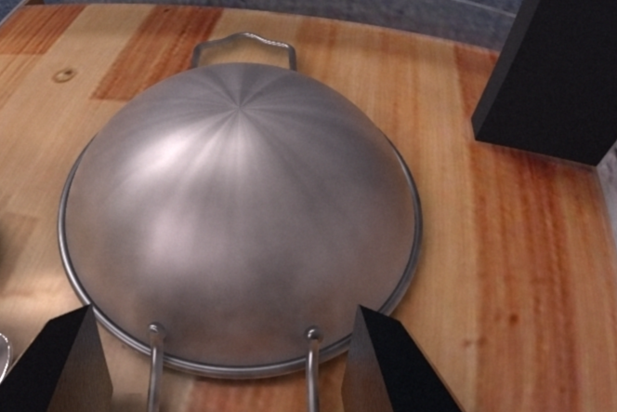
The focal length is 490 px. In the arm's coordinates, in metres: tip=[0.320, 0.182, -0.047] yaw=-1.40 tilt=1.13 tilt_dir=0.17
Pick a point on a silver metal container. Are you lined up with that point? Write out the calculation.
Silver metal container: at (295, 230)
Spot straight below the gripper: (226, 384)
Offset right in the image ≈ 0.013 m
Offset up in the image ≈ 0.024 m
Image right, in the arm's axes = (cos(yaw), sin(yaw)) = (cos(-1.40), sin(-1.40)) = (0.170, -0.985)
Image up, in the arm's axes = (-sin(yaw), cos(yaw)) = (0.985, 0.170)
Move = offset right × image right + offset up × image up = 0.013 × (0.170, -0.985) + 0.024 × (0.985, 0.170) = (0.026, -0.009) m
New position = tip + move = (0.320, 0.182) + (0.026, -0.009) = (0.346, 0.173) m
Distance to move = √(0.026² + (-0.009)²) = 0.028 m
Lined up (within 0.02 m)? 0.028 ≥ 0.02, so no
